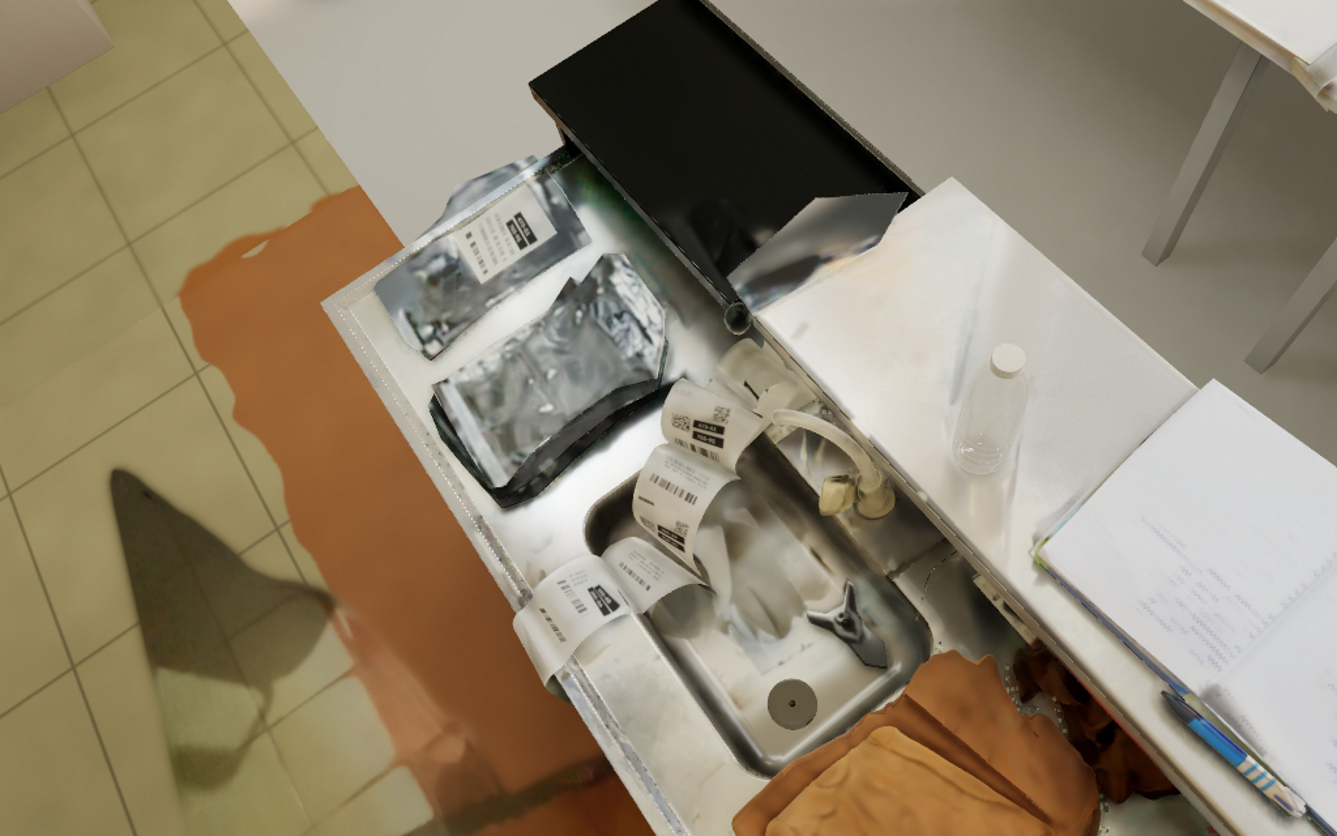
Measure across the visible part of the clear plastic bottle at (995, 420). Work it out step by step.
Real size ≈ 5.9 cm
Opposite edges: (961, 409), (1018, 428)
Apparent size = √((1018 - 961)² + (428 - 409)²) = 60 px
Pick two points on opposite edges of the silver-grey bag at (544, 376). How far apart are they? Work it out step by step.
Real size ≈ 36.6 cm
Opposite edges: (459, 437), (655, 297)
Apparent size = √((655 - 459)² + (437 - 297)²) = 241 px
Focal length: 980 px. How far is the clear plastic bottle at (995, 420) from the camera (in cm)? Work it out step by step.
Distance = focal length · real size / apparent size = 980 · 5.9 / 60 = 96.4 cm
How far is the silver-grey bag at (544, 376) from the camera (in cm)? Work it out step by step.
Distance = focal length · real size / apparent size = 980 · 36.6 / 241 = 148.8 cm
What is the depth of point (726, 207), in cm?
137.1
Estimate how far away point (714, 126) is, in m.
1.438
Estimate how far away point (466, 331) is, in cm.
155.3
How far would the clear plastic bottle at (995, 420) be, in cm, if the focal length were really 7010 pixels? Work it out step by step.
Distance = focal length · real size / apparent size = 7010 · 5.9 / 60 = 689.3 cm
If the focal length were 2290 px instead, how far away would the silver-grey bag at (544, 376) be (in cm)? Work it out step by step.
Distance = focal length · real size / apparent size = 2290 · 36.6 / 241 = 347.8 cm
